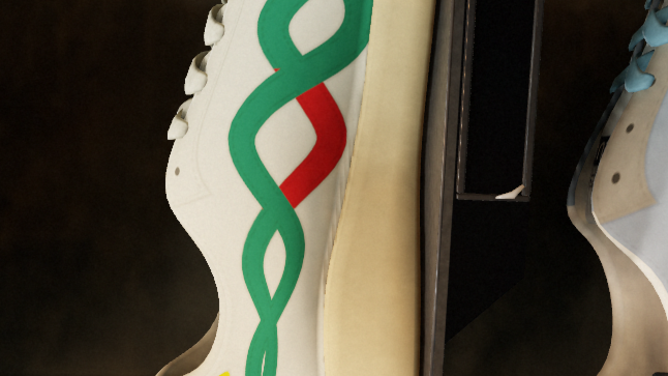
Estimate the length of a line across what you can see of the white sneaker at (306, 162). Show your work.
Actual span ≈ 8.3 cm
Edge pixels: (170, 152), (420, 171)
Span in the image = sqrt((420 - 170)^2 + (171 - 152)^2) = 251 px
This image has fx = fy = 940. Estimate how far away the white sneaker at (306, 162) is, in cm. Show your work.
Distance = focal length * actual span / span in the image = 940 * 8.3 / 251 = 31.1 cm
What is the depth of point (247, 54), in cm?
29.7
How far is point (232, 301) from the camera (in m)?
0.299
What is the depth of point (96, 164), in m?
0.416
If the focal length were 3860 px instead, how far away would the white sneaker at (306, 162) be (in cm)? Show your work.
Distance = focal length * actual span / span in the image = 3860 * 8.3 / 251 = 127.6 cm
